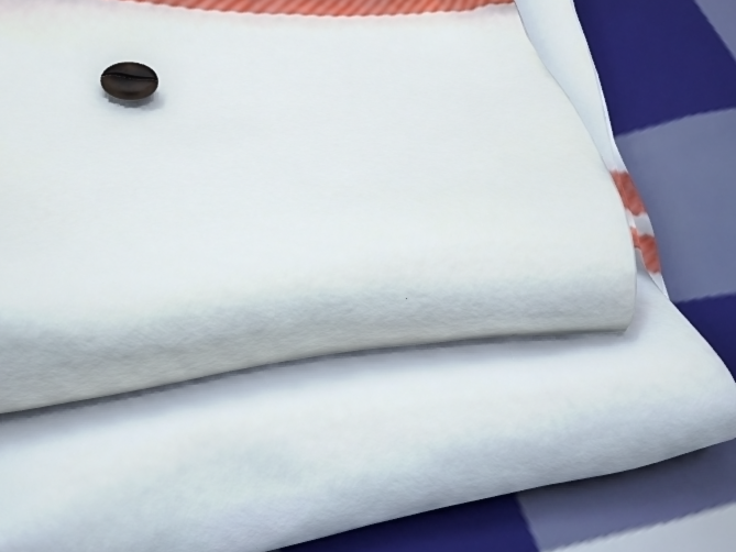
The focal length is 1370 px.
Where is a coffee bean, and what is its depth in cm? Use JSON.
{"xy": [120, 74], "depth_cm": 23.7}
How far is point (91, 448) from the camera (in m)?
0.21
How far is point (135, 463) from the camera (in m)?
0.21
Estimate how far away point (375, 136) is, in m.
0.24
